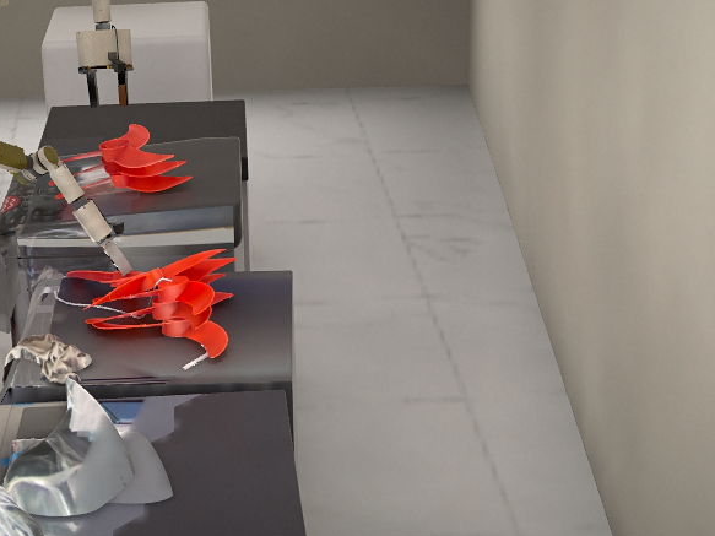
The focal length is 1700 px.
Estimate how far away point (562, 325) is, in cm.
531.5
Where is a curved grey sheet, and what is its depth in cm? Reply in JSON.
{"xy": [74, 482], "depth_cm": 299.3}
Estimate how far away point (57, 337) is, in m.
3.594
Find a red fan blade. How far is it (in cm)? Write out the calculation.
Location: (174, 269)
Endpoints: (84, 308), (222, 248)
Size in pixels = √((222 - 84)² + (308 - 248)²) = 150 px
True size ≈ 32.8 cm
Distance from the camera = focal length × true size / size in pixels = 1700 × 32.8 / 150 = 371.7 cm
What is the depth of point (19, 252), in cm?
401.7
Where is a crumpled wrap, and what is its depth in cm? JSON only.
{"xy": [10, 525], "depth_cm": 287.7}
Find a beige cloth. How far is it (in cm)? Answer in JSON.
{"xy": [65, 355], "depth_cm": 350.2}
